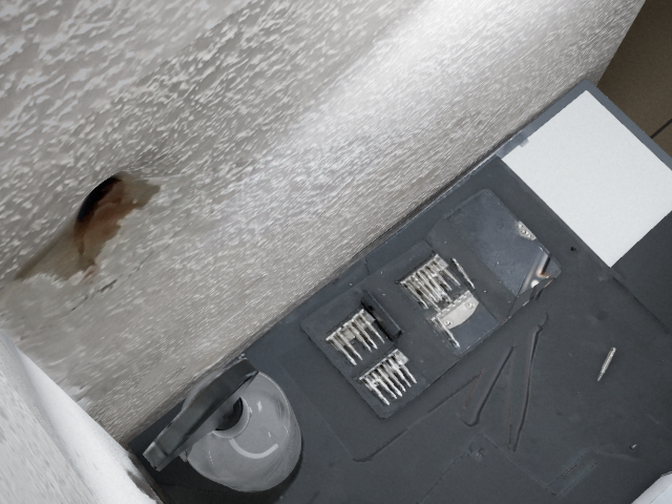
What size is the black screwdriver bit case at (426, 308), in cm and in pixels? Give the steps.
Actual size ≈ 20.3 cm
Edge pixels: (340, 372), (530, 231)
Size in the image = sqrt((530 - 340)^2 + (372 - 231)^2) = 237 px
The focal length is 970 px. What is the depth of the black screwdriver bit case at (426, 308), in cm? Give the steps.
Distance = focal length * actual size / size in the image = 970 * 20.3 / 237 = 83.1 cm
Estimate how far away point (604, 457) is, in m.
0.769
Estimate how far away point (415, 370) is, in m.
0.795
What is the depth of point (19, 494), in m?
0.231
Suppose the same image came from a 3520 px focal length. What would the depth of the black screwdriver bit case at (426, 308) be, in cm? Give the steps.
Distance = focal length * actual size / size in the image = 3520 * 20.3 / 237 = 301.5 cm
